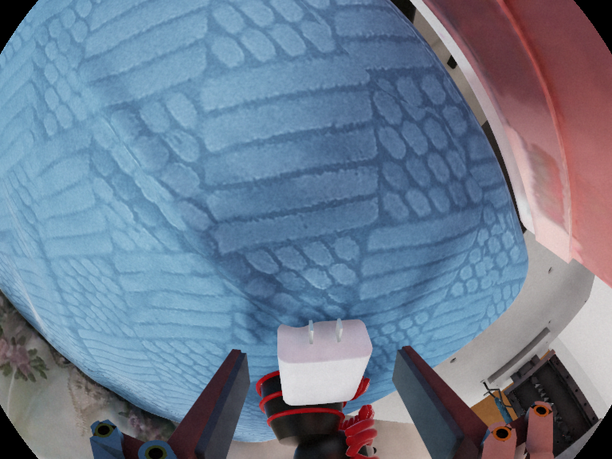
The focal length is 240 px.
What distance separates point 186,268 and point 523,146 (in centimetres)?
15.4

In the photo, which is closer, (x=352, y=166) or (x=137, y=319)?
(x=352, y=166)

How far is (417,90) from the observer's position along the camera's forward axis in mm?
75

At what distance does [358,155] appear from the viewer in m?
0.08

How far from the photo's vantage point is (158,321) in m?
0.11

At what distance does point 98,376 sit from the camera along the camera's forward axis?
14.1cm

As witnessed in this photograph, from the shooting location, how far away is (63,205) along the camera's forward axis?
0.240ft

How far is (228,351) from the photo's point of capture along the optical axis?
0.408 feet

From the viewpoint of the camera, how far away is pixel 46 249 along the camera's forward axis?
0.08m

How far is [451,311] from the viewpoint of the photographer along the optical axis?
0.430 ft

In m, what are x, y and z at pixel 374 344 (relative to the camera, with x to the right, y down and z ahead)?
(0.042, 0.071, 0.134)

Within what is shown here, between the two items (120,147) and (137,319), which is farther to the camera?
(137,319)

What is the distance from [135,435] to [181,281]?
241mm

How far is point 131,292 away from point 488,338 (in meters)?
0.40

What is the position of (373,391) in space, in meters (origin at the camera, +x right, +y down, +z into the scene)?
(0.056, 0.134, 0.165)

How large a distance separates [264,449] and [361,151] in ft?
1.30

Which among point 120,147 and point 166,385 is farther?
point 166,385
